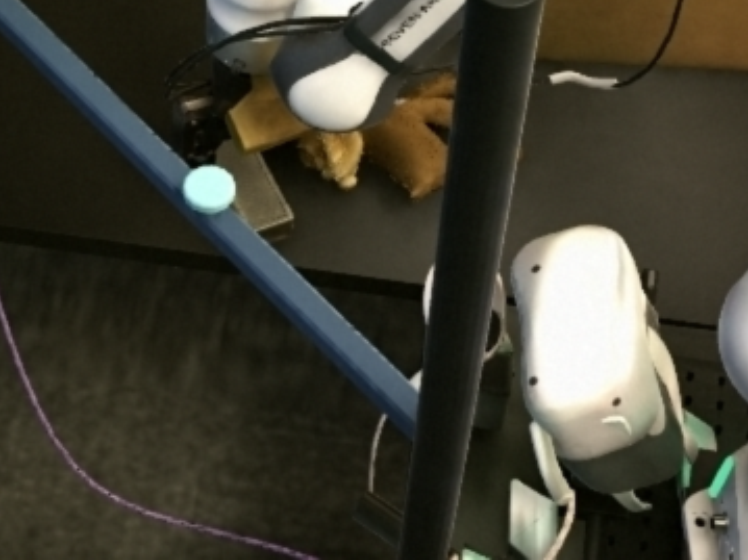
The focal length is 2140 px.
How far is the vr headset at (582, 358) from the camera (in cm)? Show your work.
Real size ≈ 20.5 cm
Edge pixels: (529, 243), (643, 487)
Apparent size = sqrt((643 - 529)^2 + (487 - 243)^2) = 269 px
Depth = focal length * real size / apparent size = 2140 * 20.5 / 269 = 163.1 cm
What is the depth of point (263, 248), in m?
1.36
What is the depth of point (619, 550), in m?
1.72
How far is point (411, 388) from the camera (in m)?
1.30
